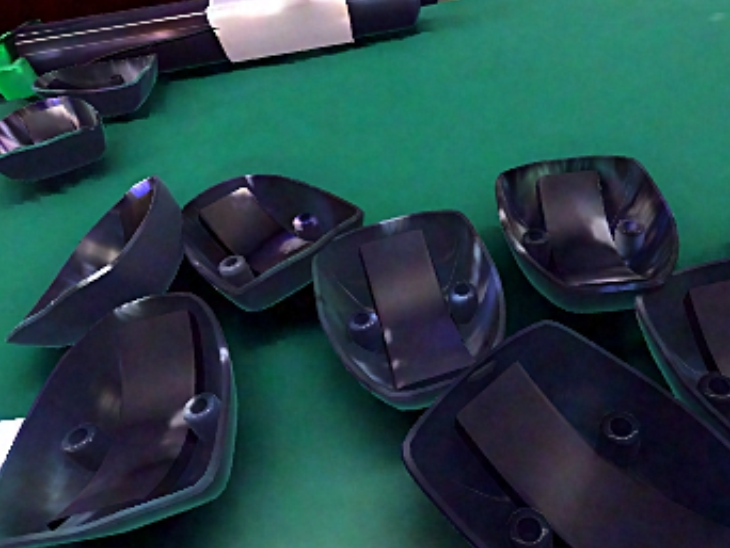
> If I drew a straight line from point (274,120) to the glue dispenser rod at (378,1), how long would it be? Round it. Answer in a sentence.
Going straight from point (274,120) to the glue dispenser rod at (378,1) covers 8 centimetres.
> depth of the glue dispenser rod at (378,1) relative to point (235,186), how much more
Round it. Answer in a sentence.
The extra depth of the glue dispenser rod at (378,1) over point (235,186) is 9 centimetres.
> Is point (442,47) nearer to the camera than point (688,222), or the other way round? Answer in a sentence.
Out of point (688,222) and point (442,47), closest to the camera is point (688,222).
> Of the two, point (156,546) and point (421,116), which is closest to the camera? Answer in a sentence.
Of point (156,546) and point (421,116), the shallower in depth is point (156,546).
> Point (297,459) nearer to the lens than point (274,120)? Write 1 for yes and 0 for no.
1
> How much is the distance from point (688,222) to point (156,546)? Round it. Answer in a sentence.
The real-world distance between point (688,222) and point (156,546) is approximately 12 centimetres.
